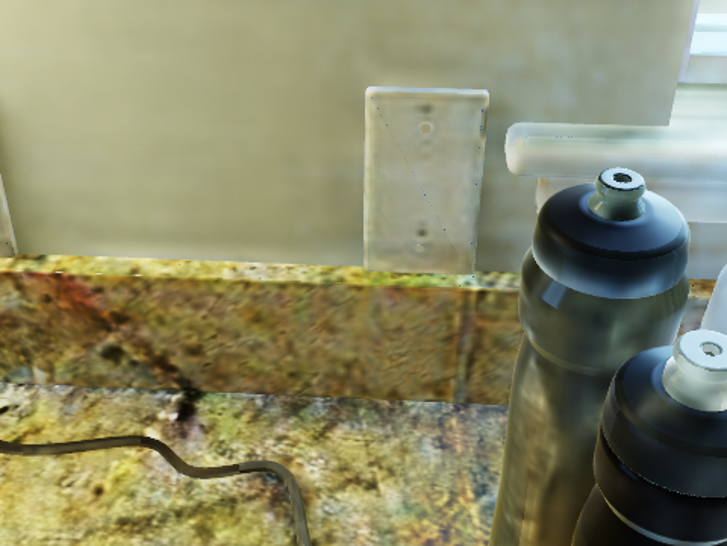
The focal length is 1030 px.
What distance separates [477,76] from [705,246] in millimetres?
185

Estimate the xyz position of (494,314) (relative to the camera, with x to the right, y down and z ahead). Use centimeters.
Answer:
(8.4, 2.7, 65.9)

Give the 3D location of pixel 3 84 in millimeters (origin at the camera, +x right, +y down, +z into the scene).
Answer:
(-213, -112, 606)

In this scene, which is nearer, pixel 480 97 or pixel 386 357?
pixel 480 97

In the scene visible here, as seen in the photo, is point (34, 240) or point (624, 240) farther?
point (34, 240)

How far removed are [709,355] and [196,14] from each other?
0.337m

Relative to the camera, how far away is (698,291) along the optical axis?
647 millimetres

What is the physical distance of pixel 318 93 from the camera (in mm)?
599

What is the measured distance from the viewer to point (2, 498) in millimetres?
632

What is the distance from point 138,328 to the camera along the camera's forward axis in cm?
68.1

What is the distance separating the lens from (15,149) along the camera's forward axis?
63.1 cm

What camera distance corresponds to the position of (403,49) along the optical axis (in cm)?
58.0

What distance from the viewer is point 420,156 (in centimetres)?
61.2

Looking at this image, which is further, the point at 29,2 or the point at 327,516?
the point at 327,516

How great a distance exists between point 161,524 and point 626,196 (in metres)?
0.346

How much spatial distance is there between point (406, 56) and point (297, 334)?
0.654 ft

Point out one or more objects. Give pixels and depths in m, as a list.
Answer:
- power cord (303, 525): 0.607 m

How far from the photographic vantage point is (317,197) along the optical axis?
25.20 inches
